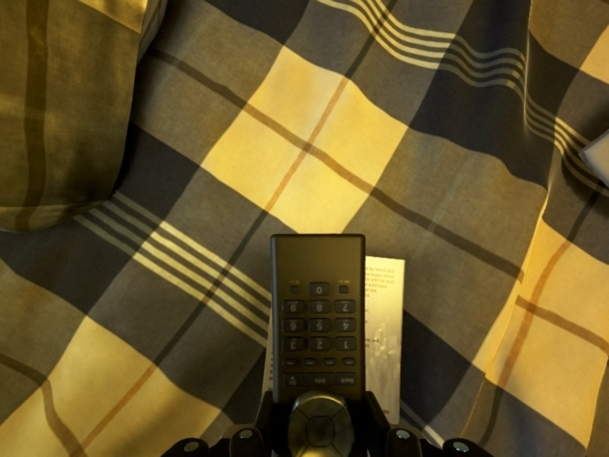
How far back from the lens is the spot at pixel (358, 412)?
128 mm
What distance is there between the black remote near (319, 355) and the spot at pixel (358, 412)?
32 mm
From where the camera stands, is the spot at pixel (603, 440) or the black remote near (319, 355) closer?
the black remote near (319, 355)
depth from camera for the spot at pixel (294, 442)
124 mm
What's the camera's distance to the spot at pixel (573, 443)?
203 mm
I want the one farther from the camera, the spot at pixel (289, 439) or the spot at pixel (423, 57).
the spot at pixel (423, 57)
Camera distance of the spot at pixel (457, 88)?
250 mm
